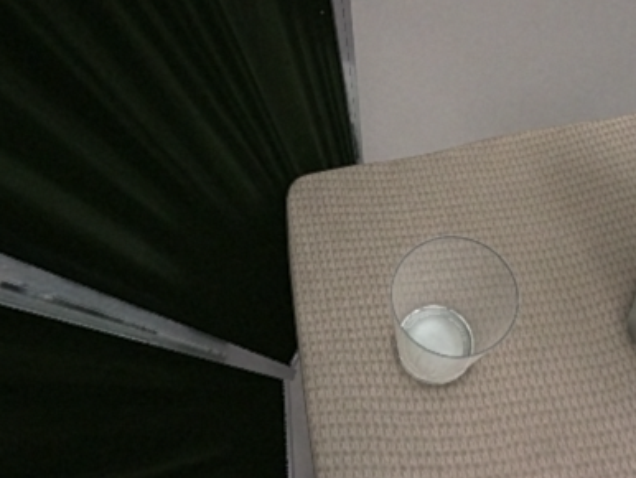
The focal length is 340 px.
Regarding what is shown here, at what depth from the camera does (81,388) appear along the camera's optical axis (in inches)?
15.00

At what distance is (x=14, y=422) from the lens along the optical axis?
1.048ft

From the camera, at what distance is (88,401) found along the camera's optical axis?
0.385 metres

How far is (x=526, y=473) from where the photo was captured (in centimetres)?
23.2

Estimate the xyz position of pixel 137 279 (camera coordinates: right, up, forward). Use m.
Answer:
(-0.191, -0.053, 0.447)

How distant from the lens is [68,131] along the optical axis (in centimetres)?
34.7

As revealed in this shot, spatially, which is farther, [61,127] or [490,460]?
[61,127]

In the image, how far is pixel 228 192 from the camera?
0.522m

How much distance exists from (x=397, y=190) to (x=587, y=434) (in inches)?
12.26

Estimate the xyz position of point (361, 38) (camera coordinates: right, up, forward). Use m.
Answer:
(0.236, 0.855, 1.596)

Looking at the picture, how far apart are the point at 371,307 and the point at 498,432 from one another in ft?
0.545

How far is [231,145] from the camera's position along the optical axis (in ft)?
1.641

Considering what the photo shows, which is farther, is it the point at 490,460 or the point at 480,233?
the point at 480,233

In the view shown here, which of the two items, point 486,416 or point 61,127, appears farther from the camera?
point 61,127

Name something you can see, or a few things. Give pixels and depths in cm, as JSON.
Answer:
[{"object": "clear cup", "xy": [458, 295], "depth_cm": 26.6}]

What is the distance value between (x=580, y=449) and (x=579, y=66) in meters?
1.609

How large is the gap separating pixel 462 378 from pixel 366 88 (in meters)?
1.381

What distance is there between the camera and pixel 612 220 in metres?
0.312
